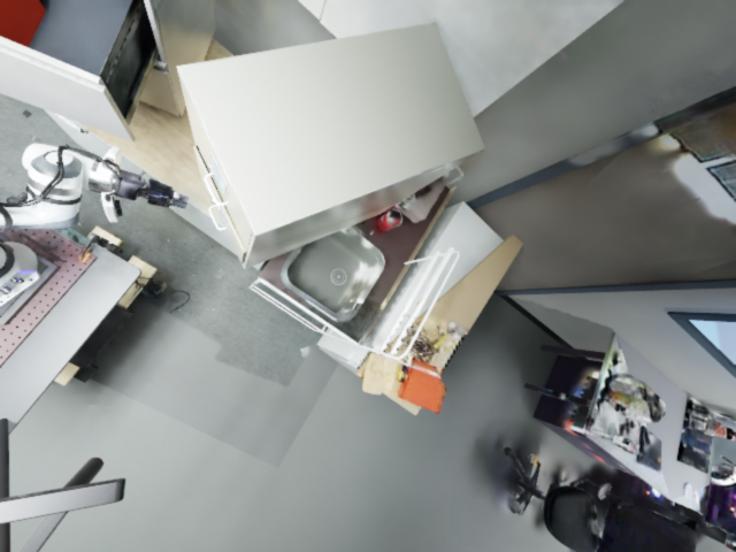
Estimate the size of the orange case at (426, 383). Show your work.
True size ≈ 20.2 cm
Edge pixels: (417, 405), (433, 367)
Apparent size = √((433 − 417)² + (405 − 367)²) = 41 px
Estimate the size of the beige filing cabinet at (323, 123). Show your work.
True size ≈ 79.9 cm
Edge pixels: (200, 172), (454, 71)
Apparent size = √((454 − 200)² + (172 − 71)²) = 273 px
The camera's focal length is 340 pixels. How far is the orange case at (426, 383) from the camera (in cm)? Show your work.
Distance = focal length × true size / apparent size = 340 × 20.2 / 41 = 167.5 cm
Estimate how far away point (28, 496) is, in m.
0.558
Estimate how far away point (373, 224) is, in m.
1.694
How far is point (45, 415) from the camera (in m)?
1.852
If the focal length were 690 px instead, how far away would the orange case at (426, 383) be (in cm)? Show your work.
Distance = focal length × true size / apparent size = 690 × 20.2 / 41 = 340.0 cm
